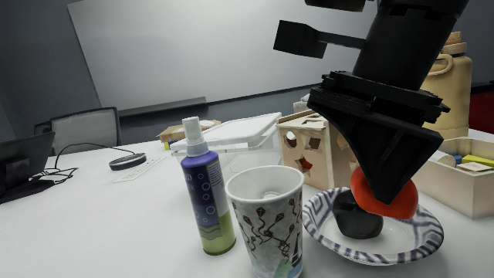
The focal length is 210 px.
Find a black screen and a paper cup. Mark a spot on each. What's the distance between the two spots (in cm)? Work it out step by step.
Black screen: pixel (30, 151), depth: about 74.7 cm
Paper cup: pixel (263, 231), depth: about 20.5 cm
Difference in the image plane: about 79.9 cm
Depth difference = 74.7 - 20.5 = 54.2 cm
Distance = sqrt(difference in the image plane^2 + depth difference^2) = sqrt(79.9^2 + 54.2^2) = 96.5 cm
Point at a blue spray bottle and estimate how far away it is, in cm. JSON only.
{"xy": [205, 177], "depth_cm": 26.3}
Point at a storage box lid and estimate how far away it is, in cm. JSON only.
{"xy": [248, 135], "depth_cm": 38.5}
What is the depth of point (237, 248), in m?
0.29
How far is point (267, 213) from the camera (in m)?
0.20
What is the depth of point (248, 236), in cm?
21.8
